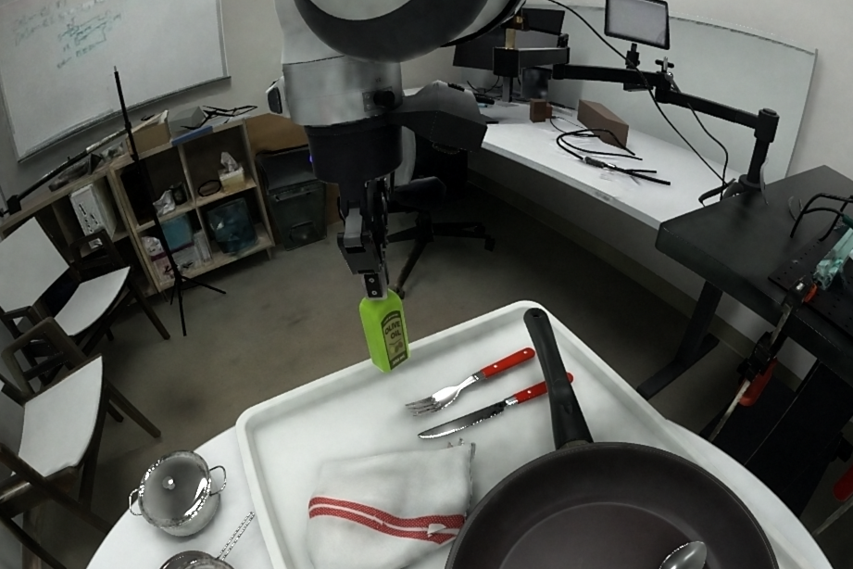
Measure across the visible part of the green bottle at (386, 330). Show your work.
Actual size ≈ 4.3 cm
Opposite edges: (365, 336), (405, 326)
Size in pixels = √((405 − 365)² + (336 − 326)²) = 41 px
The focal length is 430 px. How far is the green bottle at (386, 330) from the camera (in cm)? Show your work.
Distance from the camera = focal length × actual size ÷ size in pixels = 430 × 4.3 ÷ 41 = 45.1 cm
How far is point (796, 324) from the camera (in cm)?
37.2
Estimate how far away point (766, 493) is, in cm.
41.1
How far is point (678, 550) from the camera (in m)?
0.346
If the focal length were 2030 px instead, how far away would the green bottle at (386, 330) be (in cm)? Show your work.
Distance from the camera = focal length × actual size ÷ size in pixels = 2030 × 4.3 ÷ 41 = 212.9 cm
